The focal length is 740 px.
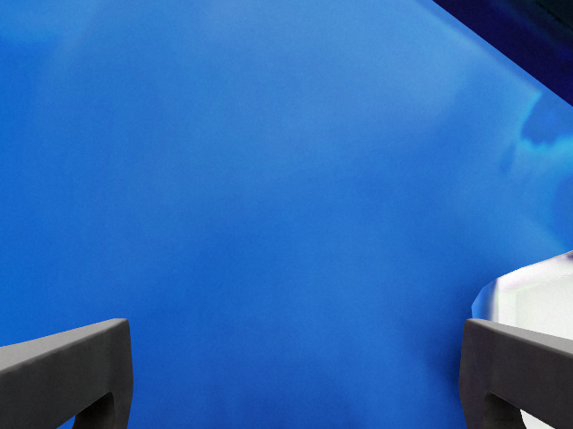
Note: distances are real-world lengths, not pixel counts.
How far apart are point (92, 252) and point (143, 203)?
0.022 meters

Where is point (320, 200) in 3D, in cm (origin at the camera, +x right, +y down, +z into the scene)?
(1.1, -0.4, 23.1)

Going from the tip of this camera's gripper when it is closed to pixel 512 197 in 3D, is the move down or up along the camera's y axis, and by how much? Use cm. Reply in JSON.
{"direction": "up", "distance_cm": 3.0}

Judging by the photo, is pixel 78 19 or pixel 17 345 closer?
pixel 17 345

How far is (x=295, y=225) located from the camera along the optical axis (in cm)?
22.8

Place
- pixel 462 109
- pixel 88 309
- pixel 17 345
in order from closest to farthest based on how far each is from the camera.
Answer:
pixel 17 345 < pixel 88 309 < pixel 462 109

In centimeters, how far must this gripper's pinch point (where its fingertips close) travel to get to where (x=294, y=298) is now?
9.2

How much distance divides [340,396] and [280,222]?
0.182 ft

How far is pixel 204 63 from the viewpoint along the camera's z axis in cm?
25.0

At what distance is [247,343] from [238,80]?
89 millimetres

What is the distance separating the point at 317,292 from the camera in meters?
0.221

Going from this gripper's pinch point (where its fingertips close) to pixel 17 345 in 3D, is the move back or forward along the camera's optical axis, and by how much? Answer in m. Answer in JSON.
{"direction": "back", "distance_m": 0.038}

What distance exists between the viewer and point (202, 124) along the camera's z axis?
0.793ft

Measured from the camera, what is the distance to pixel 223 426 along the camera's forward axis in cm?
20.7

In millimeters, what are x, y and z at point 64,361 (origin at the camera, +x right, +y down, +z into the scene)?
(-27, 18, 90)

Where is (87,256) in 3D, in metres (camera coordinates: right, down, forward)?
(-0.061, 0.013, 0.226)

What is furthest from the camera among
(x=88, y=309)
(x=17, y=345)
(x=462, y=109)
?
(x=462, y=109)

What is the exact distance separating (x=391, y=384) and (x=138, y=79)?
5.09 inches

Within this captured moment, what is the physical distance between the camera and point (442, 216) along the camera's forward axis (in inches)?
9.00

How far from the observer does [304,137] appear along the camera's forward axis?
0.785 ft

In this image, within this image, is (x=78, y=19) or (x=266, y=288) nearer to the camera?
(x=266, y=288)

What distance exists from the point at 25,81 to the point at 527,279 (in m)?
0.176

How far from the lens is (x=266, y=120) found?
0.242 metres

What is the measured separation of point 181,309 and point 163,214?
3.1cm

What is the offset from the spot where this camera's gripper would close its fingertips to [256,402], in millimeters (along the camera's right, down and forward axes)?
(-10, 29, 81)

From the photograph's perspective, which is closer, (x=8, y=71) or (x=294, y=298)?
(x=294, y=298)

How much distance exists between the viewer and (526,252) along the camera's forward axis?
0.224m
